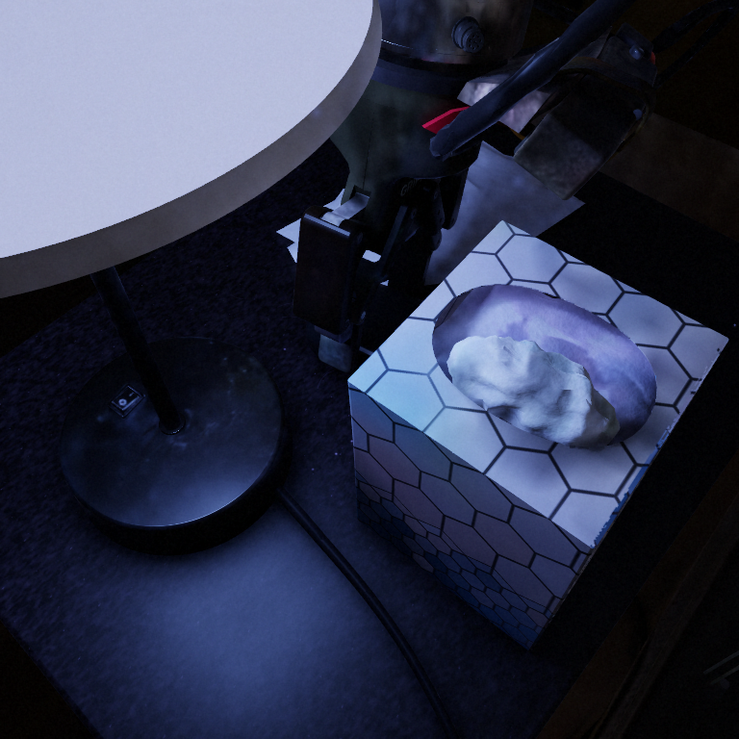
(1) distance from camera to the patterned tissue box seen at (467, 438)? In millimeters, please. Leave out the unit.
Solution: 266
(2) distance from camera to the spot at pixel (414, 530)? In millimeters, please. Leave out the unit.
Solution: 341
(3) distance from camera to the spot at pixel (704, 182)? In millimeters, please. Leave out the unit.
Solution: 1313
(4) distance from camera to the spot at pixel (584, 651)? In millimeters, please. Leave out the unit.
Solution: 348
